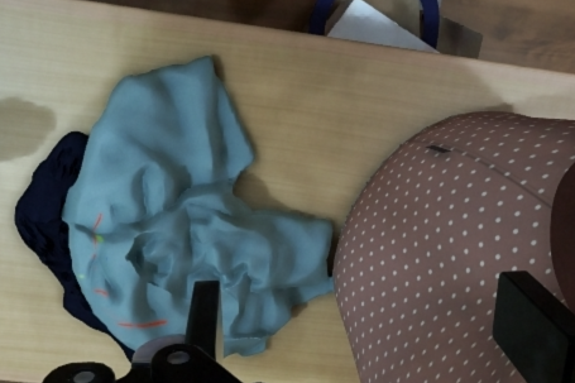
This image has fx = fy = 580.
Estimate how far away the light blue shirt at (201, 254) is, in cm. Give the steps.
Physical span ≈ 32.3 cm
Edges: (101, 115), (266, 343)
Span in pixels = √((266 − 101)² + (343 − 115)²) = 281 px
Depth = focal length × physical span ÷ span in pixels = 580 × 32.3 ÷ 281 = 66.7 cm
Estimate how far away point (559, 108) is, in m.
0.70
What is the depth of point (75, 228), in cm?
62.9
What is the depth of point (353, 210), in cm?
70.4
